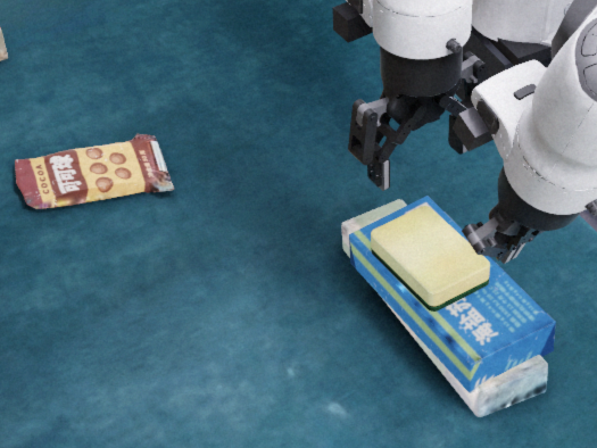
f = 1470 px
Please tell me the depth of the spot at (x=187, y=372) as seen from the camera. 1.49 m
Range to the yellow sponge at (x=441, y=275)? 1.43 m
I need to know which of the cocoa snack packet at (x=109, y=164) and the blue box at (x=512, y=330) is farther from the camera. the cocoa snack packet
